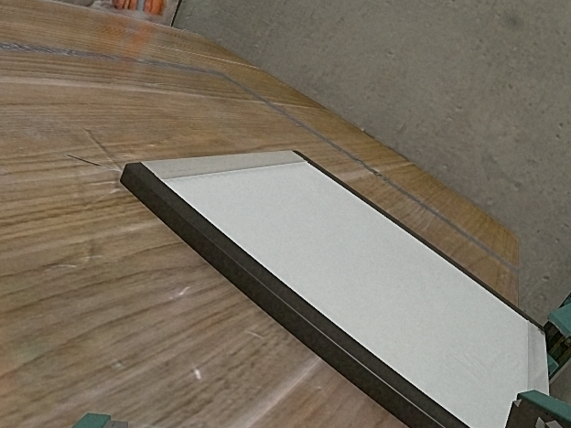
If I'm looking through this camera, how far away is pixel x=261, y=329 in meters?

0.202 meters

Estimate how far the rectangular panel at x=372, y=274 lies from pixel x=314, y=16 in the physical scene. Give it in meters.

0.652 meters

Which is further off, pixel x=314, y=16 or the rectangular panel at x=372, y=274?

pixel x=314, y=16

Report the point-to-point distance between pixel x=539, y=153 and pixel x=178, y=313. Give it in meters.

0.658 meters

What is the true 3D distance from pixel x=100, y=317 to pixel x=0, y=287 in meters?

0.039 meters

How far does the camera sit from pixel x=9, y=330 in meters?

0.131 meters

